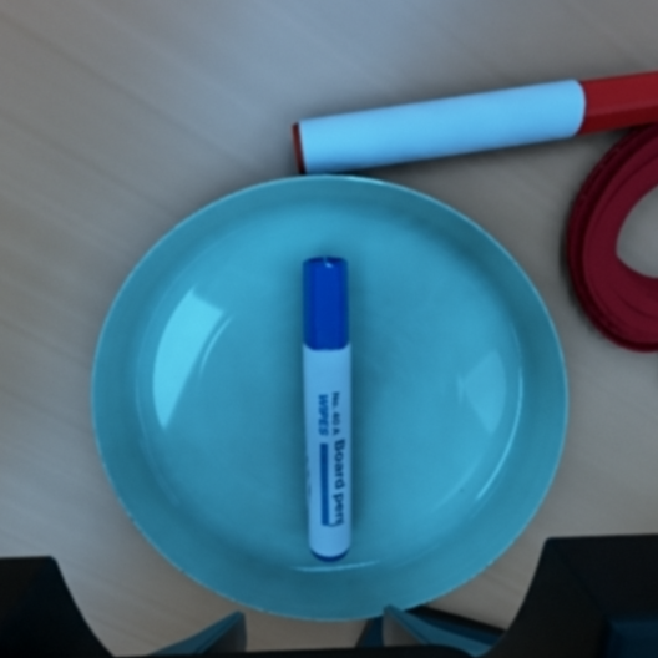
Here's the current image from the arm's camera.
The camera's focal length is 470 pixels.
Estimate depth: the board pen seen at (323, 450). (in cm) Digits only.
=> 18.1
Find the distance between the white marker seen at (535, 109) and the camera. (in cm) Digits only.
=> 15.1
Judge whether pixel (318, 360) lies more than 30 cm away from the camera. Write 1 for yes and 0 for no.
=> 0
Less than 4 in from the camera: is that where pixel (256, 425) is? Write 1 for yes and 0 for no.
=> 0
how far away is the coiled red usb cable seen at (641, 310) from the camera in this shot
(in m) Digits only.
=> 0.181
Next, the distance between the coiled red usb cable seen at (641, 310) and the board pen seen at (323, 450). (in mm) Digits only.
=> 133
